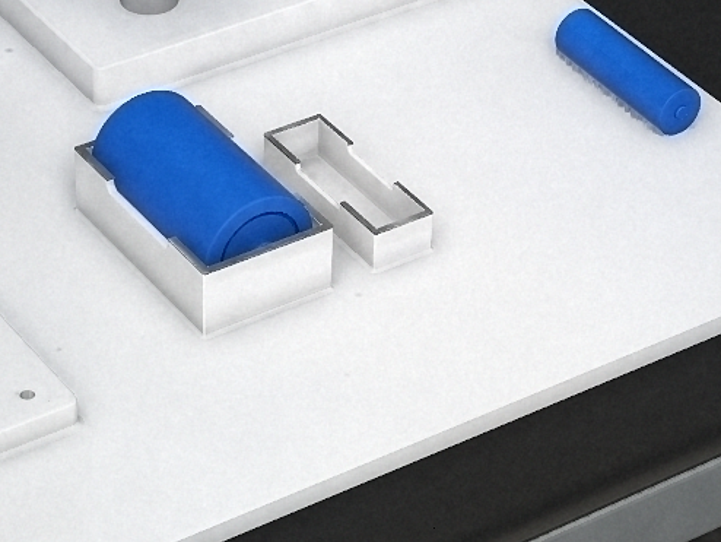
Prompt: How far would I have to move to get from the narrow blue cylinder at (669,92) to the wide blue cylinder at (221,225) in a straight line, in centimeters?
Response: 15.0 centimetres

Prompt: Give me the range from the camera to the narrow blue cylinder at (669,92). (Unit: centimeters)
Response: 84.9 centimetres

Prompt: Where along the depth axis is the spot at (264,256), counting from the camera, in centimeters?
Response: 77.5 centimetres

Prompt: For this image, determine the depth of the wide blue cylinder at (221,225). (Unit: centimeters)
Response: 76.8 centimetres

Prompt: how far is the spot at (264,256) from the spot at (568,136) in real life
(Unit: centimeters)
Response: 12.0 centimetres

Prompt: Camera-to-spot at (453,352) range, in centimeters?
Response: 77.6 centimetres

